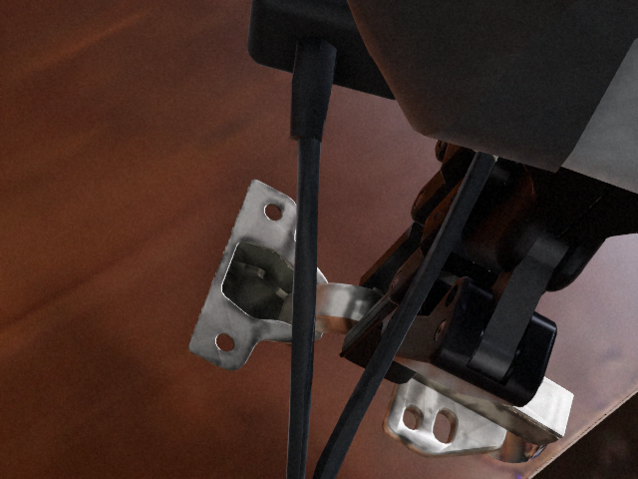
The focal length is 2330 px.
[request] Depth of the surface at (0, 143) from the viewer (mm)? Say it as you would aloud.
[reply] Six hundred ninety-three millimetres.
[request] What's the camera depth reading for the surface at (19, 224) (mm)? Say it as you would aloud.
[reply] Six hundred eighty-two millimetres.
[request] what depth is the silver cabinet hinge located at (239, 305) at
Use mm. Say it as you would aloud.
[reply] Six hundred seventy-three millimetres.
[request] Depth order question: does the surface at (367, 380) come after the surface at (484, 403) going away from the camera? (yes/no)
[reply] No.
[request] Tell me the distance from the camera to the surface at (421, 286). Use mm. Say it as you would aloud.
[reply] Five hundred four millimetres.
[request] Please tell me the depth of the surface at (193, 231) as seen from the camera. Use mm. Say it as you would aloud.
[reply] Seven hundred nine millimetres.
[request] Tell me the distance from the camera to the surface at (186, 289). Use mm. Say it as you would aloud.
[reply] Six hundred ninety-seven millimetres.
[request] How much distance lies between the surface at (193, 231) and the silver cabinet hinge located at (239, 305), point to point (mm)? Say it as you would aloud.
[reply] Forty-five millimetres.
